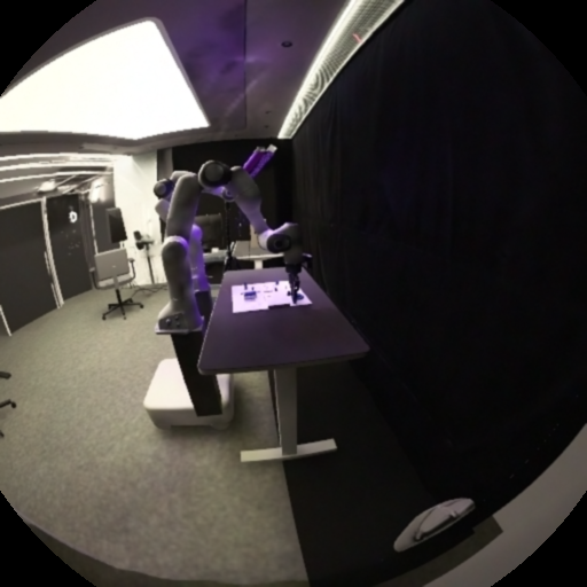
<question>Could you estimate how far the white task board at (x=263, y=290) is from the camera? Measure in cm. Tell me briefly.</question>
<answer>That's 135.6 centimetres.</answer>
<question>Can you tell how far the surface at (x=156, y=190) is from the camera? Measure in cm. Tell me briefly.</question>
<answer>Maybe 109.9 centimetres.</answer>
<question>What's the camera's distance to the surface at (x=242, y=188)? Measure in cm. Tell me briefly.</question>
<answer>About 86.9 centimetres.</answer>
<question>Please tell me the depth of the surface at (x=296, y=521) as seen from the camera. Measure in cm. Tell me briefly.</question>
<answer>Maybe 75.3 centimetres.</answer>
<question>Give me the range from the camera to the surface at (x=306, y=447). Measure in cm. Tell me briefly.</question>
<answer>It's about 113.9 centimetres away.</answer>
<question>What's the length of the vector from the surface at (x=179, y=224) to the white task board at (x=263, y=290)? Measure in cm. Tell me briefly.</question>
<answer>Straight line: 64.1 centimetres.</answer>
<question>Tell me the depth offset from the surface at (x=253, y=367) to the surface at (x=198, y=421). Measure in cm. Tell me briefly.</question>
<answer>About 45.8 centimetres.</answer>
